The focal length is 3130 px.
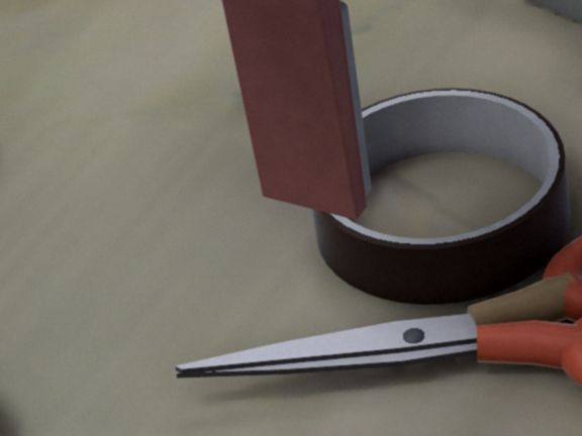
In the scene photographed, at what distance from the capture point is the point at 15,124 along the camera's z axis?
2.089 ft

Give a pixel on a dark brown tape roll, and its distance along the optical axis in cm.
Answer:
[541,149], 59.5 cm

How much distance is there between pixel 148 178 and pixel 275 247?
0.036 metres

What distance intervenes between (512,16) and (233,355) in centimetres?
12.1

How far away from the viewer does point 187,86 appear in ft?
2.099

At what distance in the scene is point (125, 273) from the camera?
0.595 meters

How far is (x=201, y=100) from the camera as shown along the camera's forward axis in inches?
25.01

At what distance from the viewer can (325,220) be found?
22.81 inches

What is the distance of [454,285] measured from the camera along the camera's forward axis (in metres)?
0.574

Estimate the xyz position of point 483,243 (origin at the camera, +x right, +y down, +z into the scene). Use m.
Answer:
(0.035, 0.005, 0.569)

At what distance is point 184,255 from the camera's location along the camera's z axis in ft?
1.960

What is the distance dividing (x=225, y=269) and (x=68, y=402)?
44mm

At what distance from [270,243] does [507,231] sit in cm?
5.1

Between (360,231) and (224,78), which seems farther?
(224,78)

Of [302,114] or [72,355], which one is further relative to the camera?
[72,355]

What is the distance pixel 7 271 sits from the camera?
600 millimetres

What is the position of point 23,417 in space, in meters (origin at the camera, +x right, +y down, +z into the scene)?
(-0.048, 0.036, 0.567)

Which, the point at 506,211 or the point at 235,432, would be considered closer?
the point at 235,432
